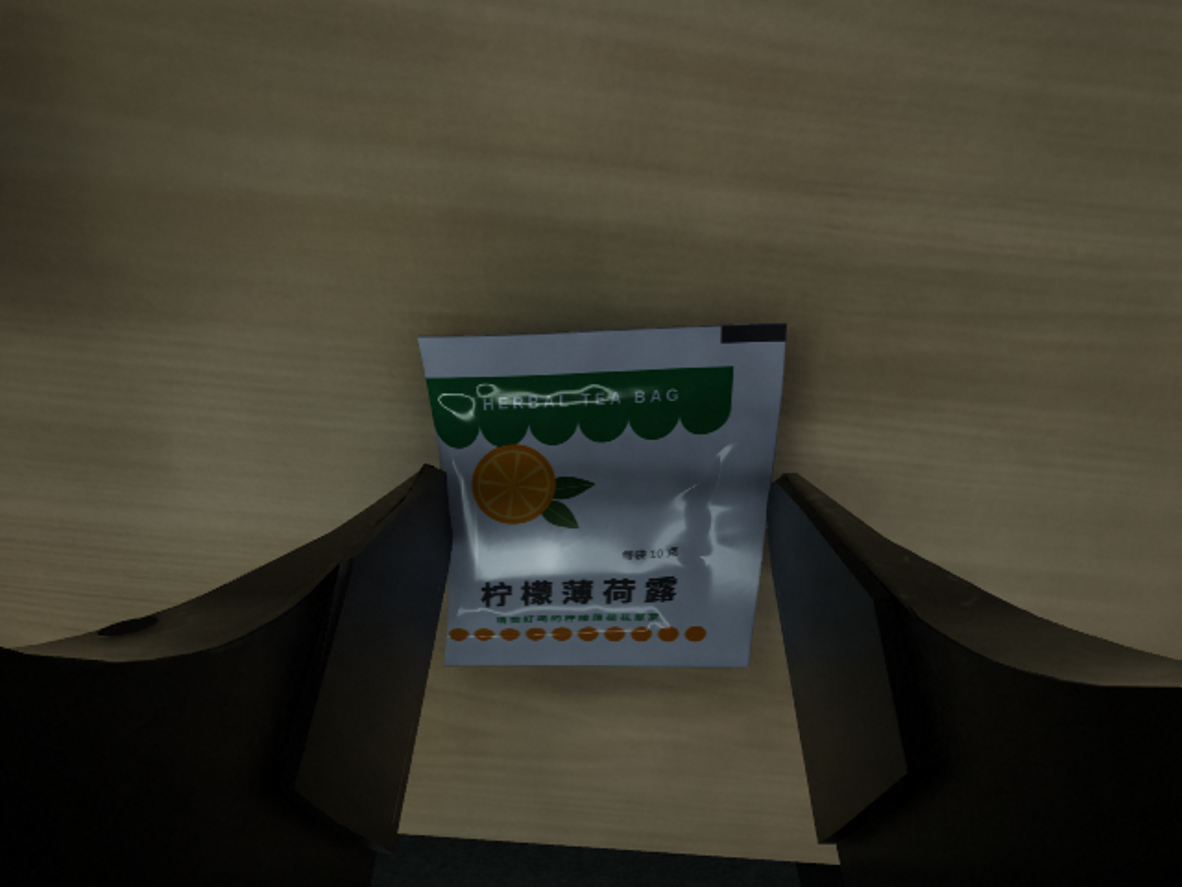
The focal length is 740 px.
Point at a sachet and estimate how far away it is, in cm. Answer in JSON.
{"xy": [614, 558], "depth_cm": 15.5}
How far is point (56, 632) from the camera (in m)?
0.20
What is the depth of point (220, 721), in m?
0.07
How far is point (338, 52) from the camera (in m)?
0.14
